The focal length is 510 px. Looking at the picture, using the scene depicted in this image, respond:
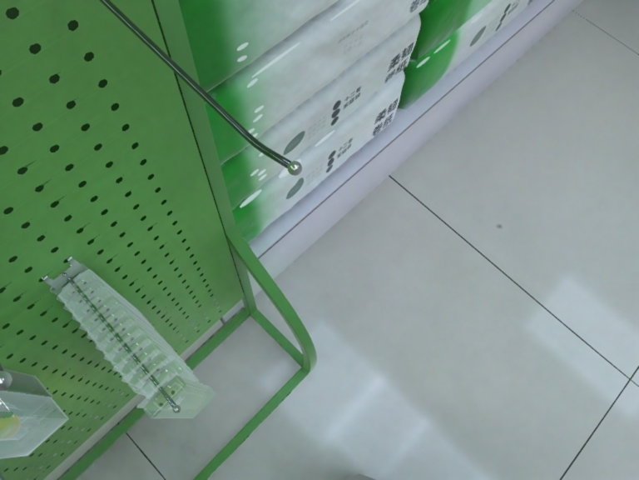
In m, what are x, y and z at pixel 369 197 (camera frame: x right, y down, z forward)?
(0.121, -0.101, 1.212)

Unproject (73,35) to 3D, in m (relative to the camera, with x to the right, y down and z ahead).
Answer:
(-0.144, -0.119, 0.295)

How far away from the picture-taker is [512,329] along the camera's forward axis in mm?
1107

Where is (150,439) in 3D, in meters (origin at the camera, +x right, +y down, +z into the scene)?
(-0.330, 0.389, 0.986)

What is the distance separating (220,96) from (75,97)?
0.792 ft

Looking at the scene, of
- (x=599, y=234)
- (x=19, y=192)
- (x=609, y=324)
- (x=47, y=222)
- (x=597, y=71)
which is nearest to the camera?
(x=19, y=192)

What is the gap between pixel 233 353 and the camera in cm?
105.7

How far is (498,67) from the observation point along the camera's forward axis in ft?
4.27

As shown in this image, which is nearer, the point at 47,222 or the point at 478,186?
the point at 47,222

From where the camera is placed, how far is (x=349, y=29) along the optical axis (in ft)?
2.10

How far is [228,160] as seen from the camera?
67.4 cm

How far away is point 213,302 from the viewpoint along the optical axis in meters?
0.83

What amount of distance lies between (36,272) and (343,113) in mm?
532

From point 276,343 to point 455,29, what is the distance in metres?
0.71

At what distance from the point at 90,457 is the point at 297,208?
0.61 meters

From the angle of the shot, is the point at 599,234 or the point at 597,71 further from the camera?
the point at 597,71

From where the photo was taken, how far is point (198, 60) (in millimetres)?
480

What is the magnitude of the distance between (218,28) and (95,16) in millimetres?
187

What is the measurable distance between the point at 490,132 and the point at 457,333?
54.2cm

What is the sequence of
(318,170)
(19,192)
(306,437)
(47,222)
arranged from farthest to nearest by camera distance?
(306,437) → (318,170) → (47,222) → (19,192)

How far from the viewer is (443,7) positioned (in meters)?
0.82

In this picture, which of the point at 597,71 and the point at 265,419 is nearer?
the point at 265,419

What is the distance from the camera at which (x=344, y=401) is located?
1032 mm
